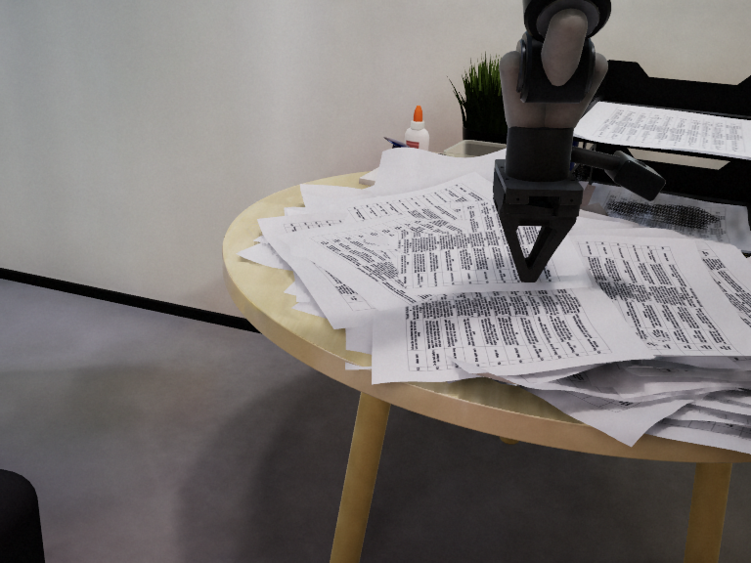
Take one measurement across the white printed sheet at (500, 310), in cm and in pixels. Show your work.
Physical size ≈ 21.7 cm
Endpoints: (372, 327), (609, 297)
Size in pixels = √((609 - 372)² + (327 - 297)²) = 239 px
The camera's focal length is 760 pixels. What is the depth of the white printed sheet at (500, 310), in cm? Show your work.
Distance = focal length · physical size / size in pixels = 760 · 21.7 / 239 = 69.0 cm
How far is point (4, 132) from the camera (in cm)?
168.3
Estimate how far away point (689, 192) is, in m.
1.160
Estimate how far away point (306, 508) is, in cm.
112.7
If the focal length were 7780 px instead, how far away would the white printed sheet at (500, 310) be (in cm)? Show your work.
Distance = focal length · physical size / size in pixels = 7780 · 21.7 / 239 = 706.4 cm
